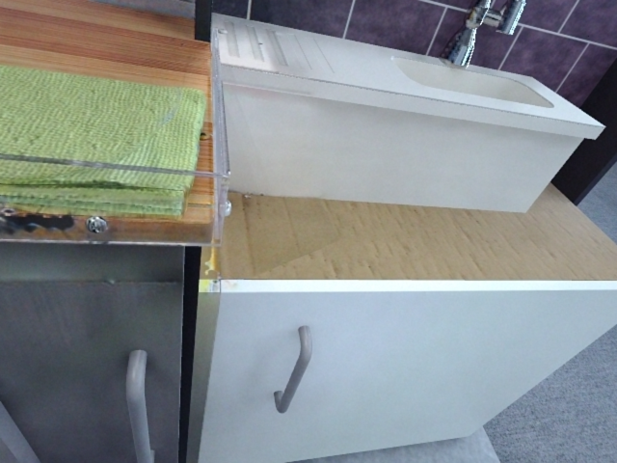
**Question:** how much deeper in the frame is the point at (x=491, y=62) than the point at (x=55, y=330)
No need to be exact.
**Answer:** 23 centimetres

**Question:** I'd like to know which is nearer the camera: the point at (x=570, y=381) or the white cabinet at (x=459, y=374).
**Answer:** The white cabinet at (x=459, y=374)

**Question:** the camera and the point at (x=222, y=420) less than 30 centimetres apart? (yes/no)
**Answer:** No

